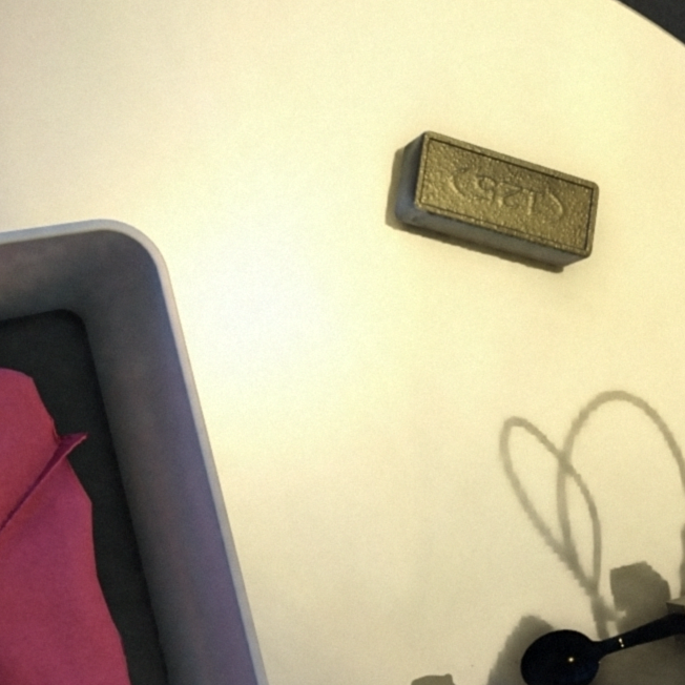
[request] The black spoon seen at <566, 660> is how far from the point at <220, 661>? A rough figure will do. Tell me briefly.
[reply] It's about 0.27 m.
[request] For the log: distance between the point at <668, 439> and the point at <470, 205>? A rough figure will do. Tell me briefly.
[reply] Roughly 0.21 m.
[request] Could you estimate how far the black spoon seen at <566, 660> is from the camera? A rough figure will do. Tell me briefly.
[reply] 0.72 m from the camera.
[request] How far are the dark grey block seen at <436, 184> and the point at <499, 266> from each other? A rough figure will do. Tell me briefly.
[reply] About 0.07 m, straight-line.
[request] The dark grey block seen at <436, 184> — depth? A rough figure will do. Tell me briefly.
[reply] About 0.71 m from the camera.
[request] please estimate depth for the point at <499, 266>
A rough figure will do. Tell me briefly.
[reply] 0.75 m, roughly.
